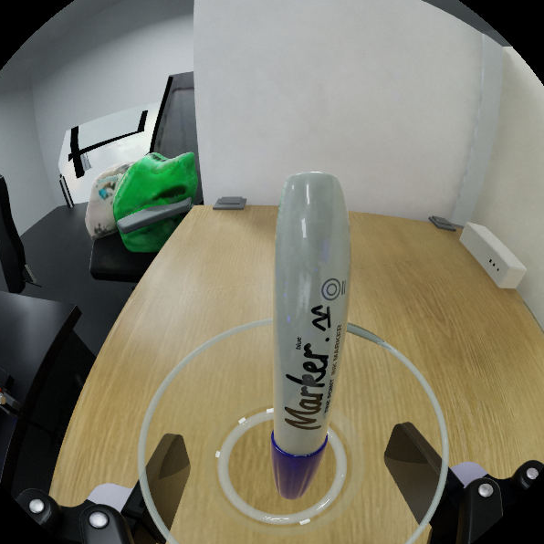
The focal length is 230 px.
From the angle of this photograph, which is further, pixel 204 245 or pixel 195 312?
pixel 204 245

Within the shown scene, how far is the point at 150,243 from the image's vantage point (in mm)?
827

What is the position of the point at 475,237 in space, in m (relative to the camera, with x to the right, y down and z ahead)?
(0.464, -0.080, 0.383)

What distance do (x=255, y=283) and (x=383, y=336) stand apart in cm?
17.7

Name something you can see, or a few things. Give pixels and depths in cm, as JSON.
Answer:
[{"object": "marker", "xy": [300, 284], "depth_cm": 5.0}, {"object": "white box", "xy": [496, 257], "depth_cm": 31.5}]

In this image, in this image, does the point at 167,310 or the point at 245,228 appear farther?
the point at 245,228

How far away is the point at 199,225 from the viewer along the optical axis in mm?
435

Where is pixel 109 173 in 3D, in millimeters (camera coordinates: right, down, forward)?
(-688, -424, 760)

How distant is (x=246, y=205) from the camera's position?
0.512 metres

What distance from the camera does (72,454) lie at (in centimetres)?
11.0

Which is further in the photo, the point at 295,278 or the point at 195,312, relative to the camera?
the point at 195,312

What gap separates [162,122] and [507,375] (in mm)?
1354

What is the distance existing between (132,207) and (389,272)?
2.745 ft

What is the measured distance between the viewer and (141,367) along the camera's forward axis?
0.201 meters

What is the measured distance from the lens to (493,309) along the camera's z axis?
0.267 m

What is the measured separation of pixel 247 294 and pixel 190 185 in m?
0.639

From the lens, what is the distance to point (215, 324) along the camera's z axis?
253 millimetres

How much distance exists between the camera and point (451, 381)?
186 millimetres
